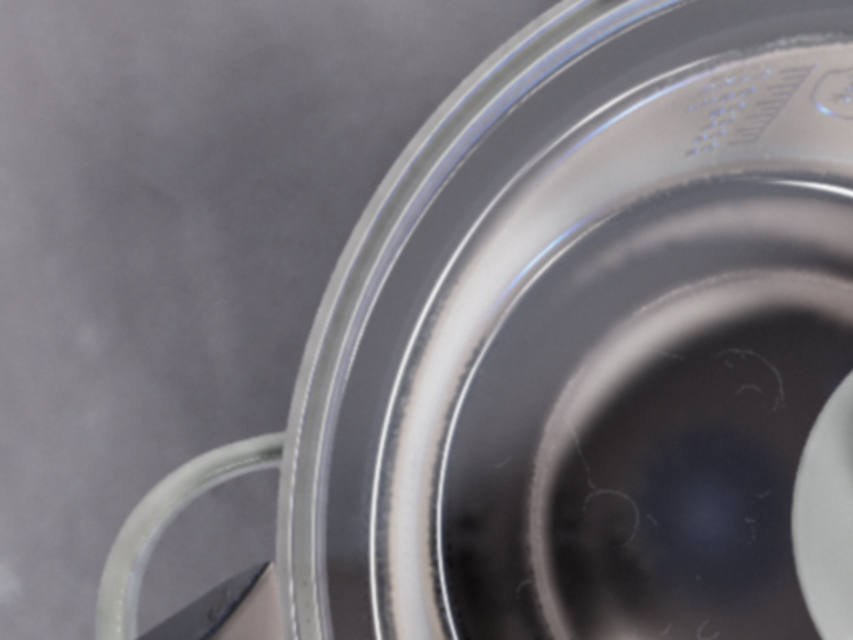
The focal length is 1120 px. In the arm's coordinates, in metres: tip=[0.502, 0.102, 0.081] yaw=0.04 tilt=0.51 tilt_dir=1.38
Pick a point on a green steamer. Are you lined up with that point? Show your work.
Green steamer: pixel (117, 574)
Going straight down, the gripper lands at: (527, 568)
Gap right in the picture ~ -0.073 m
Gap up in the picture ~ 0.000 m
Picture right, in the arm's axes = (cos(yaw), sin(yaw)) = (cos(0.04), sin(0.04)) = (0.999, 0.040)
Picture up, in the arm's axes = (-sin(yaw), cos(yaw)) = (-0.040, 0.999)
Move = gap right * picture right + gap up * picture up = -0.073 * (0.999, 0.040) + 0.000 * (-0.040, 0.999) = (-0.073, -0.003) m
New position = tip + move = (0.502, 0.102) + (-0.073, -0.003) = (0.429, 0.099) m
Length of the move = sqrt((-0.073)**2 + (-0.003)**2) = 0.073 m
Lined up (within 0.02 m)? 0.073 >= 0.02, so no
